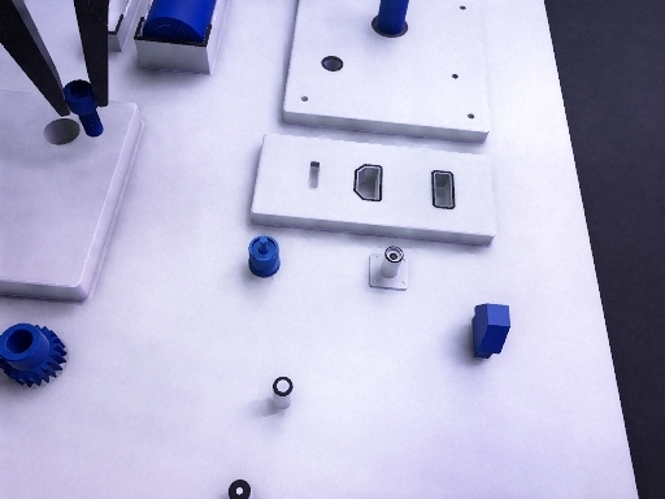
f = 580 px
Guess how far the small blue fastener near (x=81, y=103) is from the lens.
Answer:
Approx. 24.0 centimeters
Which one is more distant from the lens: the small blue block near (x=494, y=319) or the blue cylinder near (x=386, y=20)?
Answer:
The blue cylinder
I want to know how far the small blue fastener near (x=81, y=103) is from the small blue block near (x=494, y=319).
Answer:
Approx. 19.0 centimeters
